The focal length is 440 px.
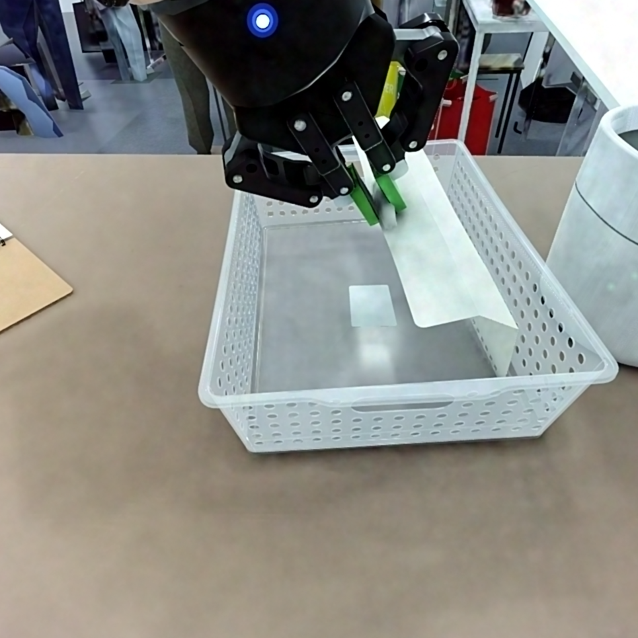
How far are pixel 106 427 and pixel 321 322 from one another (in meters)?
0.177

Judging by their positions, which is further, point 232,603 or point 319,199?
point 319,199

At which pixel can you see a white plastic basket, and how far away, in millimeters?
[336,287], 393 millimeters

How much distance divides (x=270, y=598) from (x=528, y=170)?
52.4 cm

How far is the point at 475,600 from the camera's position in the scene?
8.65 inches

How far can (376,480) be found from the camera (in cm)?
26.6

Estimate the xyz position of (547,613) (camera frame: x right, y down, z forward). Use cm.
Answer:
(11.2, 14.4, 21.5)

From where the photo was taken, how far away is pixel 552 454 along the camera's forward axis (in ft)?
0.898

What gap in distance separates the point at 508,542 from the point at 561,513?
0.121ft

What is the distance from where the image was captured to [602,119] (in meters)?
0.295

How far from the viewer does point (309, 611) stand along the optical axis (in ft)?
0.718

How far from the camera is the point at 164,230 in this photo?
47.8 cm

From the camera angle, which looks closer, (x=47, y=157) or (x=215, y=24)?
(x=215, y=24)

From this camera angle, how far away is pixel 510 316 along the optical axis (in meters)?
0.257

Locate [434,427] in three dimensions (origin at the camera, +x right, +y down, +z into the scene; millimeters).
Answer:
(69, 65, 264)

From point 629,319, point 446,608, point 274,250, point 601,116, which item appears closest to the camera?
point 446,608

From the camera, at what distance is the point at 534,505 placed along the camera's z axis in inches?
9.92

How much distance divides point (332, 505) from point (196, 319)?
0.197 metres
